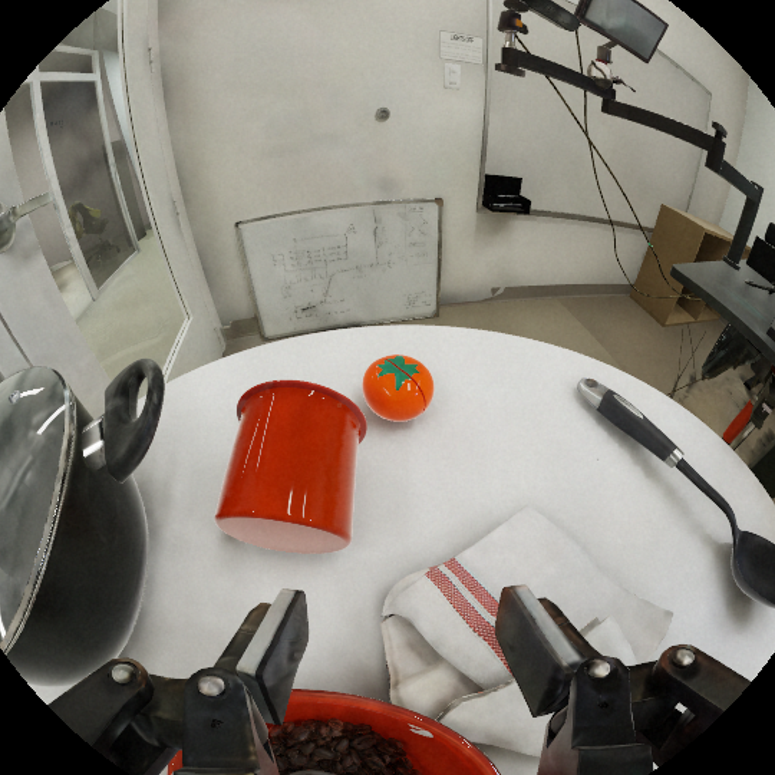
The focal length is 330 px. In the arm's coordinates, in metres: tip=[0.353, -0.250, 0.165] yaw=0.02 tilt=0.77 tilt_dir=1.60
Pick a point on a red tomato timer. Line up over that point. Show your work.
Red tomato timer: at (395, 399)
Going straight down, the gripper lands at: (398, 620)
Gap right in the image ~ 0.000 m
Gap up in the image ~ 0.151 m
Image right, in the arm's axes = (cos(yaw), sin(yaw)) = (cos(0.02), sin(0.02)) = (1.000, 0.020)
Image up, in the arm's axes = (-sin(yaw), cos(yaw)) = (-0.020, 1.000)
Move = gap right * image right + gap up * image up = 0.000 * (1.000, 0.020) + 0.151 * (-0.020, 1.000) = (-0.003, 0.151) m
Target = tip + move = (0.353, -0.250) + (-0.003, 0.151) = (0.350, -0.099) m
Distance to move = sqrt((-0.003)**2 + 0.151**2) = 0.151 m
Already lined up (within 0.02 m)? 0.151 >= 0.02, so no
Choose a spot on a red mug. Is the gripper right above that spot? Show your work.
Red mug: at (302, 452)
Going straight down, the gripper lands at: (398, 620)
Gap right in the image ~ -0.048 m
Gap up in the image ~ 0.078 m
Image right, in the arm's axes = (cos(yaw), sin(yaw)) = (cos(0.02), sin(0.02)) = (1.000, 0.020)
Image up, in the arm's axes = (-sin(yaw), cos(yaw)) = (-0.020, 1.000)
Move = gap right * image right + gap up * image up = -0.048 * (1.000, 0.020) + 0.078 * (-0.020, 1.000) = (-0.050, 0.077) m
Target = tip + move = (0.353, -0.250) + (-0.050, 0.077) = (0.303, -0.173) m
Distance to move = sqrt((-0.050)**2 + 0.077**2) = 0.092 m
Lined up (within 0.02 m)? 0.092 >= 0.02, so no
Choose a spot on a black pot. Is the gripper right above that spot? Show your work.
Black pot: at (98, 596)
Going straight down, the gripper lands at: (398, 620)
Gap right in the image ~ -0.171 m
Gap up in the image ~ -0.024 m (measured parallel to the ground, though from here the point appears above the landing spot)
Image right, in the arm's axes = (cos(yaw), sin(yaw)) = (cos(0.02), sin(0.02)) = (1.000, 0.020)
Image up, in the arm's axes = (-sin(yaw), cos(yaw)) = (-0.020, 1.000)
Move = gap right * image right + gap up * image up = -0.171 * (1.000, 0.020) + (-0.024) * (-0.020, 1.000) = (-0.171, -0.027) m
Target = tip + move = (0.353, -0.250) + (-0.171, -0.027) = (0.182, -0.277) m
Distance to move = sqrt((-0.171)**2 + (-0.027)**2) = 0.173 m
Lined up (within 0.02 m)? 0.173 >= 0.02, so no
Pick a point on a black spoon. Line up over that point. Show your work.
Black spoon: at (603, 401)
Going straight down, the gripper lands at: (398, 620)
Gap right in the image ~ 0.195 m
Gap up in the image ~ 0.159 m
Image right, in the arm's axes = (cos(yaw), sin(yaw)) = (cos(0.02), sin(0.02)) = (1.000, 0.020)
Image up, in the arm's axes = (-sin(yaw), cos(yaw)) = (-0.020, 1.000)
Move = gap right * image right + gap up * image up = 0.195 * (1.000, 0.020) + 0.159 * (-0.020, 1.000) = (0.192, 0.163) m
Target = tip + move = (0.353, -0.250) + (0.192, 0.163) = (0.545, -0.087) m
Distance to move = sqrt(0.192**2 + 0.163**2) = 0.252 m
Already lined up (within 0.02 m)? 0.252 >= 0.02, so no
